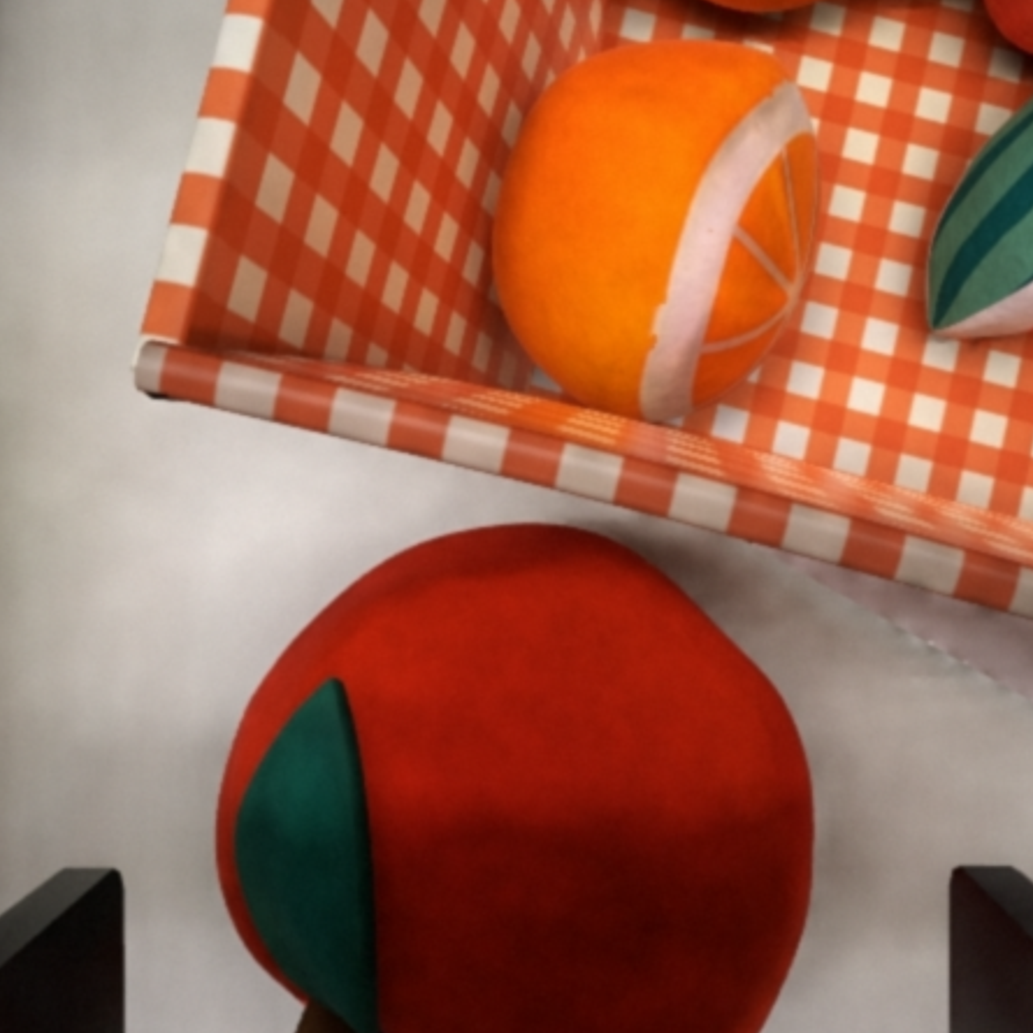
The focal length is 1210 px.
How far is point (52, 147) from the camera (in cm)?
21.6
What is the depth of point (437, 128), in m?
0.152
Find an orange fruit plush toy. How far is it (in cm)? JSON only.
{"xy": [593, 247], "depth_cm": 15.3}
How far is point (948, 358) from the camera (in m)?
0.206
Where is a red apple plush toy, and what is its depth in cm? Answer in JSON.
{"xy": [419, 827], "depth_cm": 13.0}
